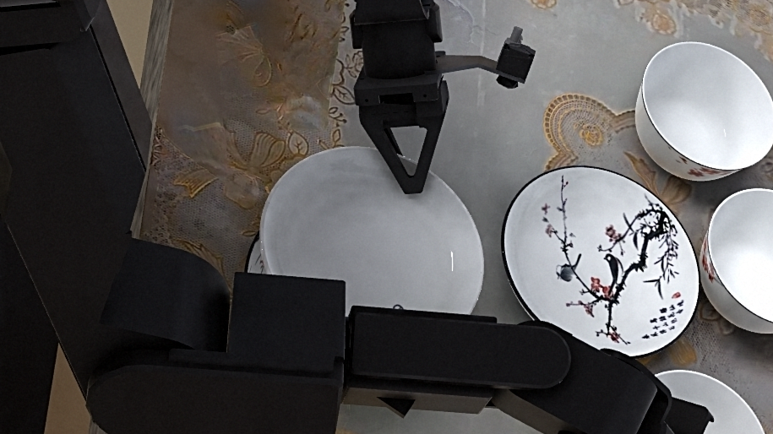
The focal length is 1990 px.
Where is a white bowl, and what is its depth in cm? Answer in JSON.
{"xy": [705, 98], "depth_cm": 181.1}
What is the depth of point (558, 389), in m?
1.351
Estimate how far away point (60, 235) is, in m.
1.228
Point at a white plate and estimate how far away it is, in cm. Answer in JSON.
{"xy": [631, 291], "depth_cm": 169.1}
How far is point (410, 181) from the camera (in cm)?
158.8
